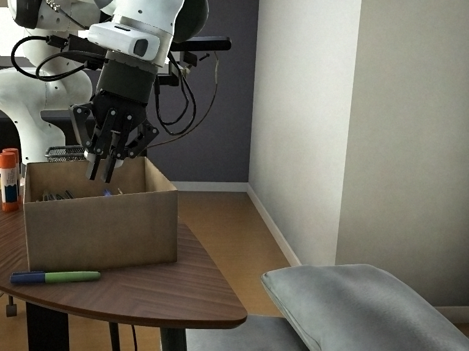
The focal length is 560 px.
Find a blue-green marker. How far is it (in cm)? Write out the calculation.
Pixel: (40, 278)
Opposite edges: (10, 278), (100, 275)
Size in the image = √((100 - 10)² + (278 - 275)²) = 90 px
True size ≈ 11.0 cm
Depth = focal length × true size / size in the image = 560 × 11.0 / 90 = 68.4 cm
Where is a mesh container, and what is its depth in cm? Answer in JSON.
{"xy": [49, 156], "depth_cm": 97.0}
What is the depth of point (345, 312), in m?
1.123
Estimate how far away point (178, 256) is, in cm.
82.1
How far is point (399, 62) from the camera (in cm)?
240.1
